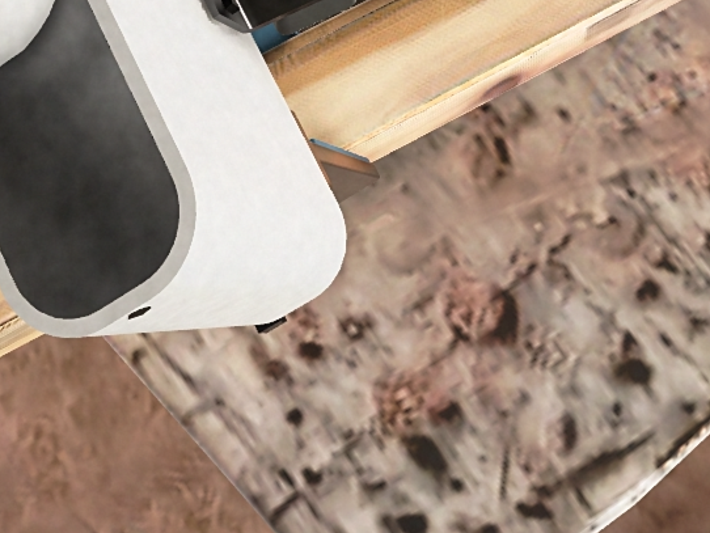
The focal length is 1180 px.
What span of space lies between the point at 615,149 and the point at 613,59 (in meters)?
0.04

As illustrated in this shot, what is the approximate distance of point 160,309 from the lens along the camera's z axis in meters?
0.24

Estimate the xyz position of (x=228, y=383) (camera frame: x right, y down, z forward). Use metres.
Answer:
(-0.045, 0.042, 0.418)

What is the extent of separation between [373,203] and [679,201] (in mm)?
113

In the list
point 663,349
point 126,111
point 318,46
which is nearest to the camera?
point 126,111

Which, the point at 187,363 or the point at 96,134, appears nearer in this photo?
the point at 96,134

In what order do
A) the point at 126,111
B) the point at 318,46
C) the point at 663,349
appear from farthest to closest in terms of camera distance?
the point at 663,349
the point at 318,46
the point at 126,111

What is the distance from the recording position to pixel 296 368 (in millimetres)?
420

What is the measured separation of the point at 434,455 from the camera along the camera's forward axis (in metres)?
0.41

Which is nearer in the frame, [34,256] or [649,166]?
[34,256]

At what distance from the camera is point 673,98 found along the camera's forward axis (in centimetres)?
45.1

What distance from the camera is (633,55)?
455 millimetres

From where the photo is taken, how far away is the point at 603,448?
0.42 meters

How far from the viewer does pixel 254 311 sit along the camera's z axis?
283 mm

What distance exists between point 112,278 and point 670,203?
0.27 m

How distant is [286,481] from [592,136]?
17.1 cm

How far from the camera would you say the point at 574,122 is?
44.8cm

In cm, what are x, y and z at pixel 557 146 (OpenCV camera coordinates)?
(7.6, -4.5, 44.5)

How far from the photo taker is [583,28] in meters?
0.40

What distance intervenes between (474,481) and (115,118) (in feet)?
0.75

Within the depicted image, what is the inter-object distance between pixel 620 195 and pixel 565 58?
5.8cm

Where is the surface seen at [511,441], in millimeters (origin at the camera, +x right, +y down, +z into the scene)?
(55, 62, 416)

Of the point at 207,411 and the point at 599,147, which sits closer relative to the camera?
the point at 207,411
